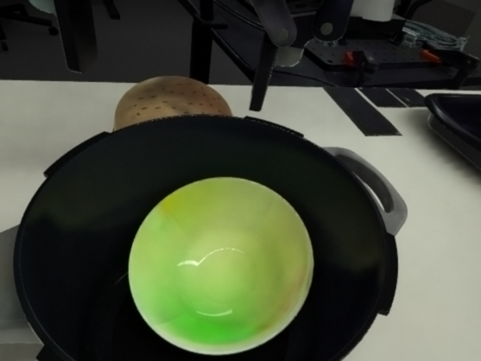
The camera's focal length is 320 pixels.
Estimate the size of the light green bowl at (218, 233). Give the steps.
Real size ≈ 8.2 cm
Edge pixels: (128, 266), (313, 266)
Size in the image = 313 − 128 = 185 px
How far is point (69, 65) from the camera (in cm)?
15.9
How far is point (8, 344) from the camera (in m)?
0.14
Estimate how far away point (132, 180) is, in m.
0.15
